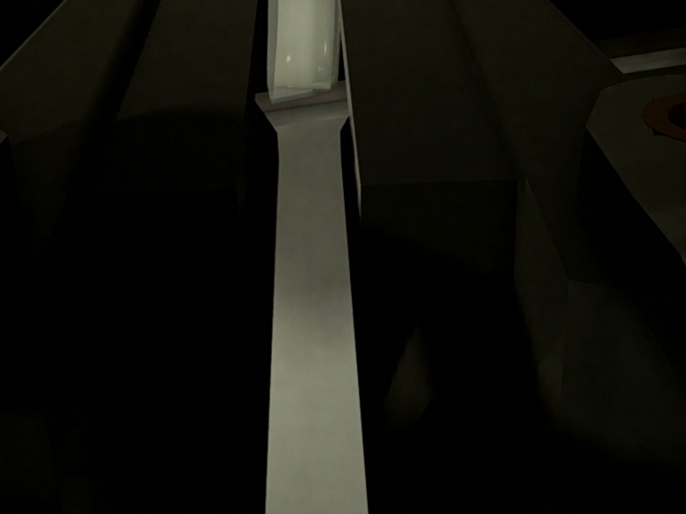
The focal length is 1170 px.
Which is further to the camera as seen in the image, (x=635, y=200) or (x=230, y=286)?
(x=230, y=286)

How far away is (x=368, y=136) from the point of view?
0.061 metres

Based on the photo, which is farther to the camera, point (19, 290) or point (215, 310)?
point (215, 310)

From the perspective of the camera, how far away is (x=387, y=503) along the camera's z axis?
0.065 m

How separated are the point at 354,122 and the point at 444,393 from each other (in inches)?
0.60

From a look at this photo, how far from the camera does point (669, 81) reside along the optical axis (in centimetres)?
5.1

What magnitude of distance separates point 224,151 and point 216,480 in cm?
1.8

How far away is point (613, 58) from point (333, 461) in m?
0.765

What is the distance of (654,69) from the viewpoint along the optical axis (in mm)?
909

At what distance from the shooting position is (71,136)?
0.197ft

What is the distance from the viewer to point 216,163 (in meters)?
0.059

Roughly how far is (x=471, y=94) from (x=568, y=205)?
0.017 metres

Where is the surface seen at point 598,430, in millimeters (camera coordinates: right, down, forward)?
(10, 7, 48)

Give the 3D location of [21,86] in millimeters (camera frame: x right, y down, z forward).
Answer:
(-18, -10, 67)

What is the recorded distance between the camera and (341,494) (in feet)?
3.020

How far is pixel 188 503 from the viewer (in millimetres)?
65

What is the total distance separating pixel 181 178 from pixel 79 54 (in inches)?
0.74

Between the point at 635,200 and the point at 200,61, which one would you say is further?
the point at 200,61

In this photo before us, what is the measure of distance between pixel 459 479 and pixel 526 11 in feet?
0.103

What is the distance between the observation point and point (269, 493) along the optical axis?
3.030 ft

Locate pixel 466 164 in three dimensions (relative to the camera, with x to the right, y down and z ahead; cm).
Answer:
(0.6, -0.5, 5.8)
